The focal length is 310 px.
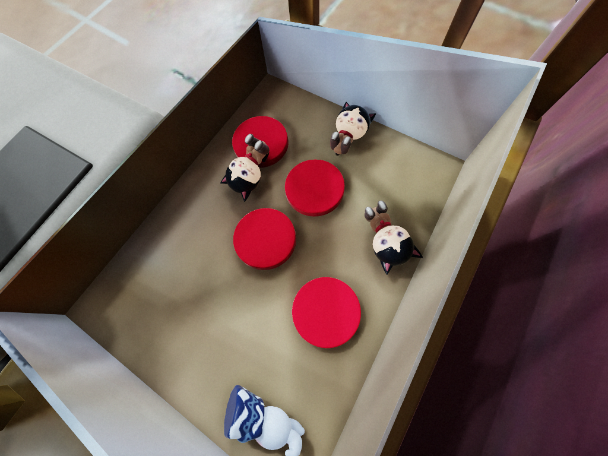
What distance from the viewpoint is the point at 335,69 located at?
9.08 inches

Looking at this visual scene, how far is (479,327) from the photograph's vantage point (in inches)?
11.33

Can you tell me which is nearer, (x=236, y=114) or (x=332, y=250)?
(x=332, y=250)

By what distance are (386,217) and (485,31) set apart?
2.735 feet

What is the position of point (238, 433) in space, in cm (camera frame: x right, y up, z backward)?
(-3.5, -10.9, -16.4)

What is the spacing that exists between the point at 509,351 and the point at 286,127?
243mm

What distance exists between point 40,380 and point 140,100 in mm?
773

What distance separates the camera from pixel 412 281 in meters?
0.203

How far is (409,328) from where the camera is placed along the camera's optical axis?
0.496 feet

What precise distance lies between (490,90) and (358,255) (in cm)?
12.8

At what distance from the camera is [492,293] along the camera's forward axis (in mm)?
295

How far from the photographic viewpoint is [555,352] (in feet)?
0.597

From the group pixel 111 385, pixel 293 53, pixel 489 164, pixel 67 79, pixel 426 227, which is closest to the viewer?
pixel 489 164

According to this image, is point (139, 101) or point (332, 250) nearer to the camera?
point (332, 250)

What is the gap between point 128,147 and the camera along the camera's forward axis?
48.3 centimetres

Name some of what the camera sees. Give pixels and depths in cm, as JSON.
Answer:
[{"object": "figurine", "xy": [239, 171], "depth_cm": 22.0}]

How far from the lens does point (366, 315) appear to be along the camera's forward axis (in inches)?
8.07

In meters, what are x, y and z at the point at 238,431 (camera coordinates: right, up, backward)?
(-0.035, -0.108, -0.163)
